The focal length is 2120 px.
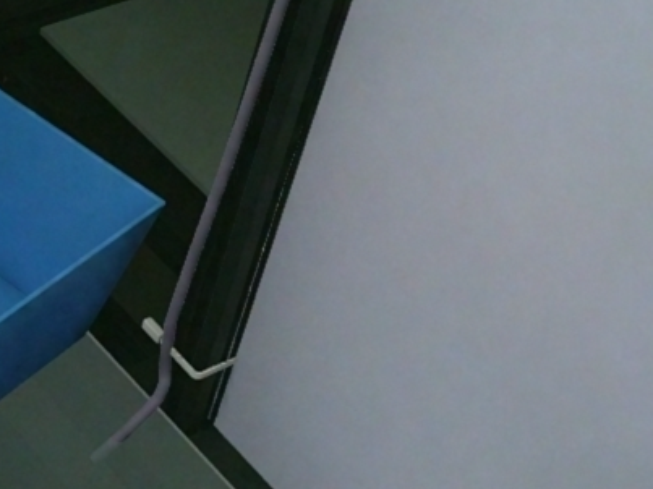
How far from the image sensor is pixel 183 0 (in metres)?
1.439

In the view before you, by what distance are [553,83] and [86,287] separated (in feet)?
1.059

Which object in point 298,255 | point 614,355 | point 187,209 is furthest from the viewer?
point 187,209

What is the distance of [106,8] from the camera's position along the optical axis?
141.1 centimetres

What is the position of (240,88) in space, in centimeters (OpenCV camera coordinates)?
(-5.6, -10.2, 138.5)

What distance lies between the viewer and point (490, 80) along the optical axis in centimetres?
92.4

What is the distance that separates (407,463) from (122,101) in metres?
0.395

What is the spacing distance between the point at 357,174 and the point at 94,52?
0.410 metres

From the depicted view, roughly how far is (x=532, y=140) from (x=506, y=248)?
5.8cm

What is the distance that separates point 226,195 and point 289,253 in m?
0.045

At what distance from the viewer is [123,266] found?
1145 mm

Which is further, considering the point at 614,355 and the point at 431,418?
the point at 431,418

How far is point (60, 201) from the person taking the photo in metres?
1.157

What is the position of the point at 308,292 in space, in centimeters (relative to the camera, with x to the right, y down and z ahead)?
(-0.9, 2.4, 106.6)

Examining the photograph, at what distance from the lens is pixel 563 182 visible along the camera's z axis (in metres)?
0.911

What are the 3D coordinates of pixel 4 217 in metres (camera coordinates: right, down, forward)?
(-0.180, -0.015, 1.181)

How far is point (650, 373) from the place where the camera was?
0.907 m

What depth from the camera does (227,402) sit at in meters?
1.149

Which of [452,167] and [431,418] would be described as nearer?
[452,167]

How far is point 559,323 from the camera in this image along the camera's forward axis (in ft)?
3.080

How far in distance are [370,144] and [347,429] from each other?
0.163 m

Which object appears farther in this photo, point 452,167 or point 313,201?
point 313,201

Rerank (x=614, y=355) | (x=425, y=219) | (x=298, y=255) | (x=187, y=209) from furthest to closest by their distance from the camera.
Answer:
1. (x=187, y=209)
2. (x=298, y=255)
3. (x=425, y=219)
4. (x=614, y=355)
